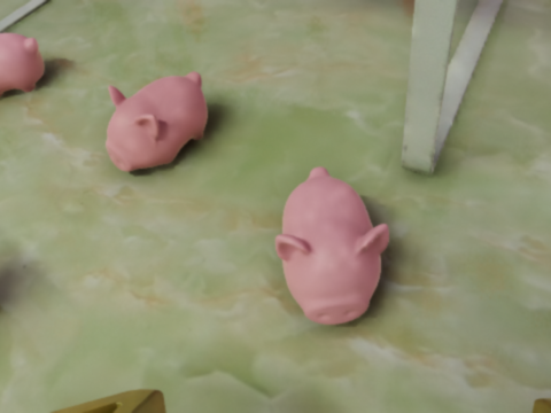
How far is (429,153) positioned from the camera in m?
0.17

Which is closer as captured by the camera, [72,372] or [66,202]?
[72,372]

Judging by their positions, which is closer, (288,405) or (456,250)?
(288,405)

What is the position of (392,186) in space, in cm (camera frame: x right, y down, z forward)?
(4.5, -0.8, 18.1)

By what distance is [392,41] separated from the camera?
0.808 feet

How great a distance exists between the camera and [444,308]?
0.15 meters

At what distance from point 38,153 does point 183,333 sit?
0.409 ft

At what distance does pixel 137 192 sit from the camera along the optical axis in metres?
0.20

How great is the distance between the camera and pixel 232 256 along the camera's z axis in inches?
6.67

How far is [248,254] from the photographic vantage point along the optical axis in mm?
169

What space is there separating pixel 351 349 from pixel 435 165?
0.276ft

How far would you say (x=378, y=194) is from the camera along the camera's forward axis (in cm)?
18.0

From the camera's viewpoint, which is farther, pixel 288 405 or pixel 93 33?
pixel 93 33

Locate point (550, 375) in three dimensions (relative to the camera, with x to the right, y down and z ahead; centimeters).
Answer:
(7.6, 4.7, 12.9)

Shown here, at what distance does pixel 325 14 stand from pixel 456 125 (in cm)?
11.7

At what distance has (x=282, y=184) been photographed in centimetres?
18.9

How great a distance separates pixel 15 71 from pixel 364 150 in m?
0.18

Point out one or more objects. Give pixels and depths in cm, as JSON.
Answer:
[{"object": "pink plastic toy pig", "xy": [347, 278], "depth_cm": 13.4}]
